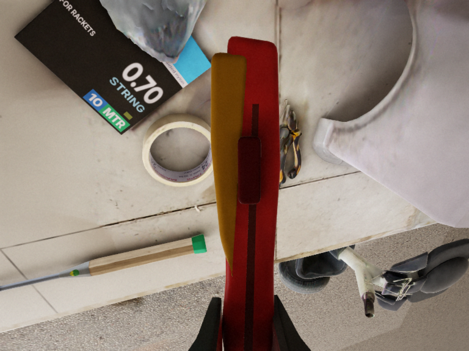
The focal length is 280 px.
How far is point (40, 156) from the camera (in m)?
0.324
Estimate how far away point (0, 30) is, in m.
0.251
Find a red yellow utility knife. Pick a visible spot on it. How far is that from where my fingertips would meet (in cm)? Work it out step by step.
Where the fingertips would meet: at (246, 318), depth ~ 14.2 cm
Red yellow utility knife: at (256, 100), depth ~ 10.5 cm
Ahead = object depth - fingertip depth = 10.5 - 14.2 = -3.7 cm
Right of the fingertips ~ 0.2 cm
Down from the fingertips ~ -10.1 cm
Distance = sqrt(ahead**2 + right**2 + down**2) = sqrt((-3.7)**2 + 0.2**2 + (-10.1)**2) = 10.8 cm
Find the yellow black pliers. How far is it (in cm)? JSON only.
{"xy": [297, 136], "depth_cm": 37.5}
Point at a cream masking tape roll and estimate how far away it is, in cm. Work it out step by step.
Position in the image: (193, 174)
Edges: (177, 113), (177, 186)
Apparent size = 186 - 113 = 73 px
Real size ~ 9.4 cm
Depth = focal length * real size / apparent size = 280 * 9.4 / 73 = 36.1 cm
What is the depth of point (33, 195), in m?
0.351
